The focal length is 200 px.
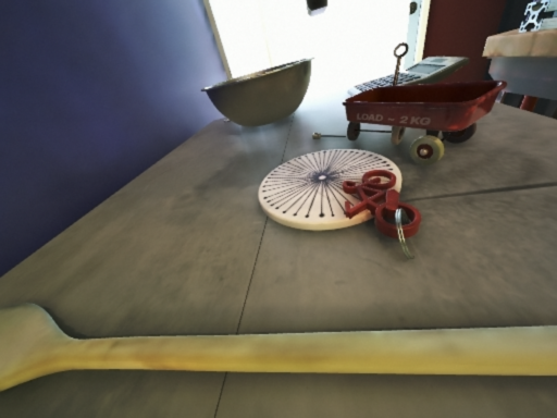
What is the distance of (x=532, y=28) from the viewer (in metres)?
0.34

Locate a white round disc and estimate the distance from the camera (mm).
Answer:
(305,205), 134 mm

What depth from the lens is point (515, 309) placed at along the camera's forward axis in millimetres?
71

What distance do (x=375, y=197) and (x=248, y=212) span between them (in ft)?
0.29

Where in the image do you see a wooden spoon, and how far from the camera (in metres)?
(32, 332), 0.105 metres

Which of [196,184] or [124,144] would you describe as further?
[124,144]

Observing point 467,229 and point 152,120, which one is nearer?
point 467,229

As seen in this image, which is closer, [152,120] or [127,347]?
[127,347]

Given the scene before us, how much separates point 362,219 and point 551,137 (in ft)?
0.51

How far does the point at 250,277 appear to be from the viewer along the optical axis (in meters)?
0.11

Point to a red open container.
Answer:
(447, 112)

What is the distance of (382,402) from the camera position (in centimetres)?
6.1

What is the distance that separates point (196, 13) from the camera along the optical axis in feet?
1.89

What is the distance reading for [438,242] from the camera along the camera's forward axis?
0.10 m

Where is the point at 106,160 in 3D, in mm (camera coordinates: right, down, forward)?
(-236, -66, 280)

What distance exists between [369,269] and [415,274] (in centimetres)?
1.8

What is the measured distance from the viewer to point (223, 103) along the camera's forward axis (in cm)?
31.5

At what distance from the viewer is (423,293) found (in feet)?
0.27

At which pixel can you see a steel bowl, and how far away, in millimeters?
(282, 98), 304 millimeters

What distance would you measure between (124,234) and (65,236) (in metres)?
0.08

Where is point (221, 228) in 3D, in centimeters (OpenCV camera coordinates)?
(-4.2, 1.4, 15.0)
